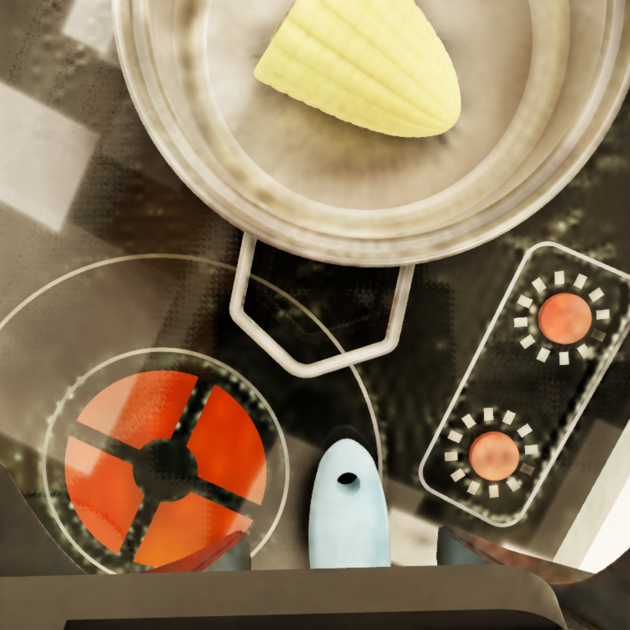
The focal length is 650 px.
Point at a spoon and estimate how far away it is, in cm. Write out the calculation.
Location: (335, 512)
Edges: (311, 504), (385, 502)
Span in pixels = √((385 - 311)² + (504 - 502)²) = 74 px
Actual span ≈ 1.8 cm
Distance = focal length · actual span / span in pixels = 650 · 1.8 / 74 = 15.8 cm
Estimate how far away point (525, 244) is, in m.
0.15
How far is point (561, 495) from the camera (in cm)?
15.9
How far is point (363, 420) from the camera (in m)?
0.16
